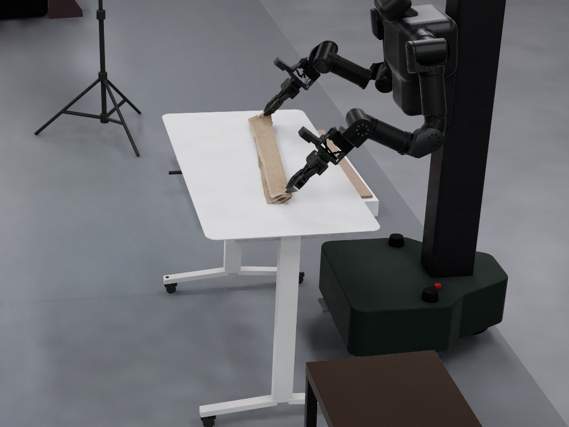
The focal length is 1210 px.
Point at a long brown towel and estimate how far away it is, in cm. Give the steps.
Pixel: (271, 164)
Edge pixels: (258, 161), (280, 156)
Size in pixels = sqrt((280 - 258)^2 + (161 - 156)^2) = 23 px
Actual size ≈ 8.6 cm
Depth = focal length * actual size / size in pixels = 1210 * 8.6 / 23 = 452.4 cm
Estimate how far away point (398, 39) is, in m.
4.306
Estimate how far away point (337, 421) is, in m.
2.898
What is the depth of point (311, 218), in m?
4.141
